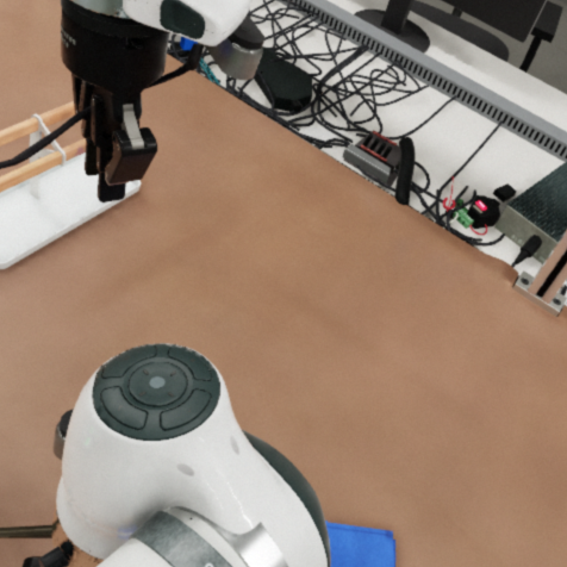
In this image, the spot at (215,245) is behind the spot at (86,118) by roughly 0.447 meters.
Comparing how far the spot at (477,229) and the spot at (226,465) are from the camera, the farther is the spot at (477,229).
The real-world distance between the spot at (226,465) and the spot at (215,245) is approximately 0.643 meters.
